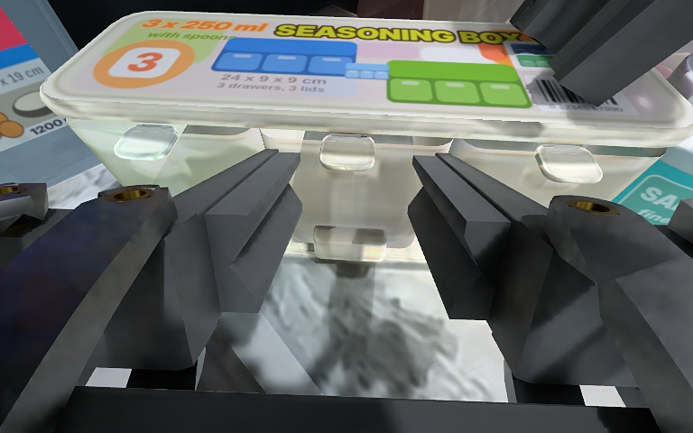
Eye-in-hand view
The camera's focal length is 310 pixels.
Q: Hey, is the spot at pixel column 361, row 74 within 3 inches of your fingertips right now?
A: Yes
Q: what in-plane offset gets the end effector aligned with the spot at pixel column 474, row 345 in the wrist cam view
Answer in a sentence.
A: In the wrist camera view, aligning the jaws with the spot at pixel column 474, row 345 takes a move of 2.3 inches right and 3.3 inches down.
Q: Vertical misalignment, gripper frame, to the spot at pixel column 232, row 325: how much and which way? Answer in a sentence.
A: In the gripper's frame, the spot at pixel column 232, row 325 sits relative to its pointing line, up or down, at 2.9 inches down.
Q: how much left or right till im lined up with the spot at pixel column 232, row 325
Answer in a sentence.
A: The horizontal offset in the image from the tool tip to the spot at pixel column 232, row 325 is 2.3 inches left.
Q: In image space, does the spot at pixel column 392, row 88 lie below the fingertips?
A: No.
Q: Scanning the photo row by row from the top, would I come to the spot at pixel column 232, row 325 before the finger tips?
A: No.
